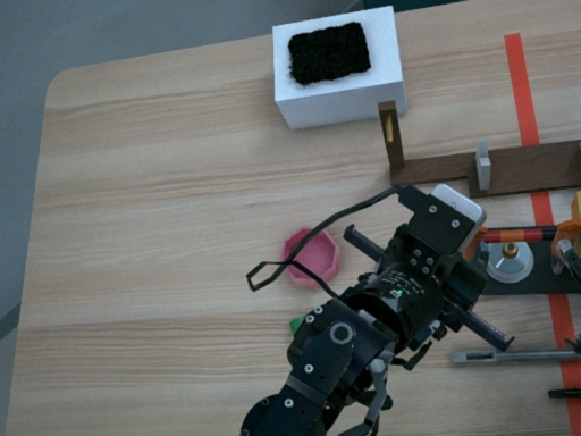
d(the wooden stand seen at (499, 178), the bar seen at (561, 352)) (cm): 20.6
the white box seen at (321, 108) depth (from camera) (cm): 81.0
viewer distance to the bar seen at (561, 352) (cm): 67.8
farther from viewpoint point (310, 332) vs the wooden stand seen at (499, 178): wooden stand seen at (499, 178)
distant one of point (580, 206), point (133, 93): point (133, 93)
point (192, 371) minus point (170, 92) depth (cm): -15.3
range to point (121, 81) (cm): 95.5
